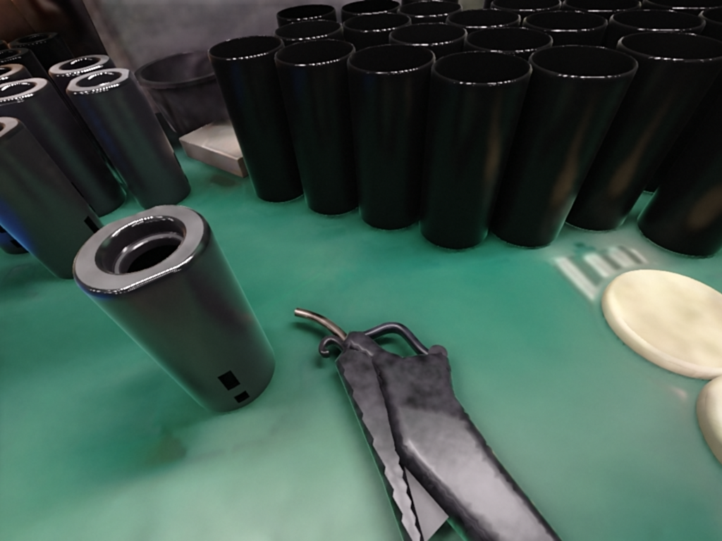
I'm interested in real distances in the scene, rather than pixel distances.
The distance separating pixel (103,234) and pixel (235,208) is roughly 7.4 inches.
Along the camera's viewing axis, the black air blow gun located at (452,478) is 5.6 inches out.
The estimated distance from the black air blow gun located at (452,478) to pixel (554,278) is 6.2 inches.
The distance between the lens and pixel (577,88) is 7.0 inches.
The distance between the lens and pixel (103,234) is 5.3 inches.
